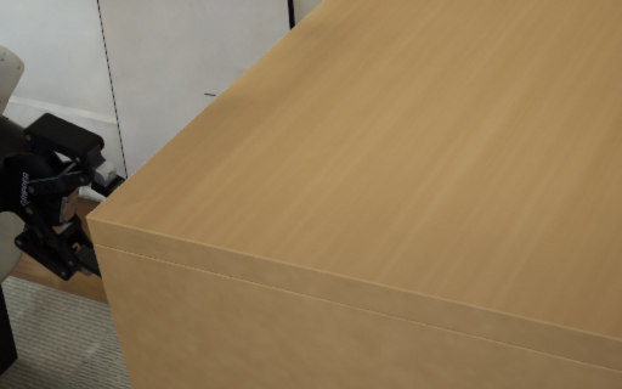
[request] So how far away from us is the spot at pixel 389,339 in this picture in mm? Tell me briefly.
[reply] Its depth is about 626 millimetres.
[request] Estimate how far from the lens the spot at pixel 213,240 is. Measure in mm. Tell me briefly.
[reply] Somewhere near 657 millimetres.
[request] camera to the spot at pixel 481,185 distance pls
Measure in mm. Tell me briefly.
[reply] That's 672 millimetres.
[request] i need the depth for the spot at pixel 141,83
Measure in mm. Tell me briefly.
[reply] I'd estimate 1799 millimetres.
[request] Which one is farther, camera-wise: the spot at pixel 72,105 or the spot at pixel 606,26? Tell me briefly.
[reply] The spot at pixel 72,105 is further.
[request] The spot at pixel 213,240 is how far from the spot at pixel 215,300 in mm? Tell me briefly.
[reply] 41 millimetres or so.
